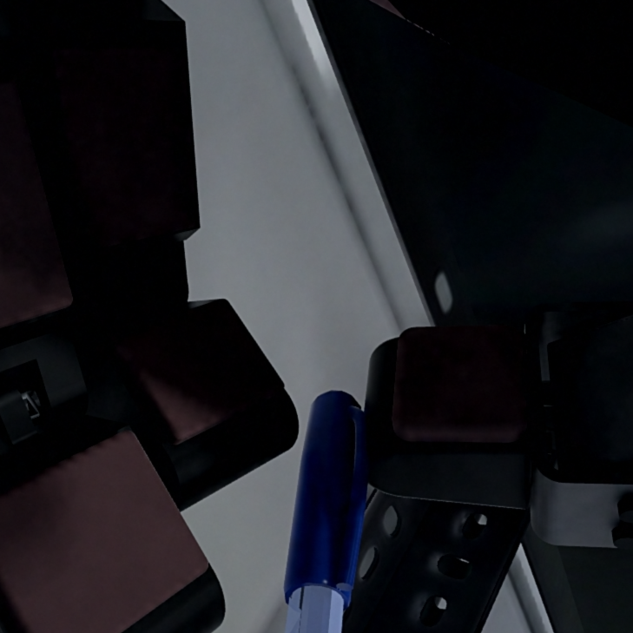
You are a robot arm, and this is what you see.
Input: Camera distance of the spot at (38, 125)? Answer in a sentence.
Output: That's 10.6 cm.
Input: Camera distance of the spot at (601, 389)? Answer in a sentence.
Output: That's 12.1 cm.
Input: Camera distance of the spot at (151, 355)? Answer in a sentence.
Output: That's 11.3 cm.
Input: Camera distance of the spot at (615, 303)? Answer in a sentence.
Output: That's 13.1 cm.
